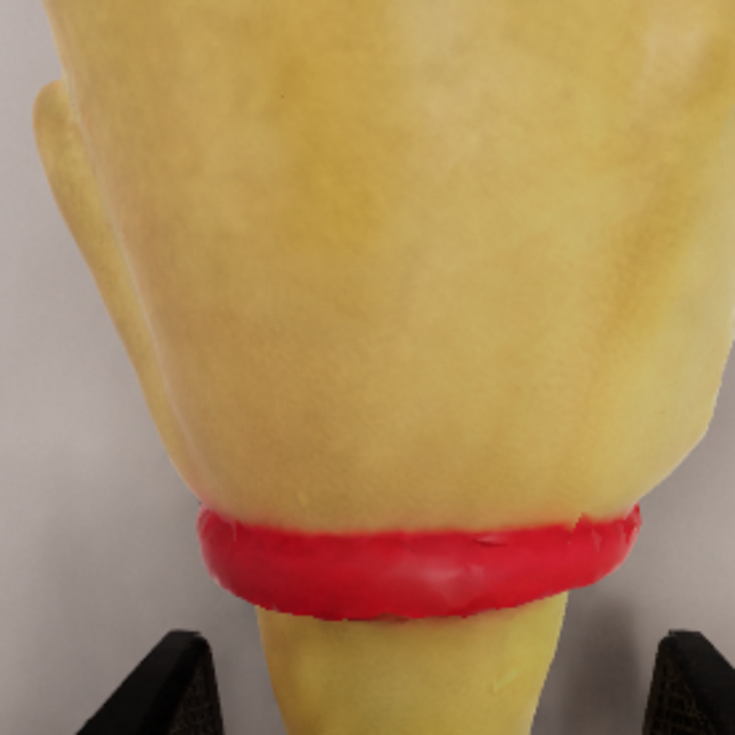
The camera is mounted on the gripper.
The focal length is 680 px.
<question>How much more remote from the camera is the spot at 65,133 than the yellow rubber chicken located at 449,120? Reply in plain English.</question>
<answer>Roughly 23 mm farther from the camera.</answer>
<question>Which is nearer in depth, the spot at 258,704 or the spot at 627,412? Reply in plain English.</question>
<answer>The spot at 627,412, it seems.</answer>
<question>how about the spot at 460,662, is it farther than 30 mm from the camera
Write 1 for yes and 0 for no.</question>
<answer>1</answer>
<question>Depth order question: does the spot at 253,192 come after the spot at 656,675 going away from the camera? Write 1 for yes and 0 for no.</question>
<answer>0</answer>
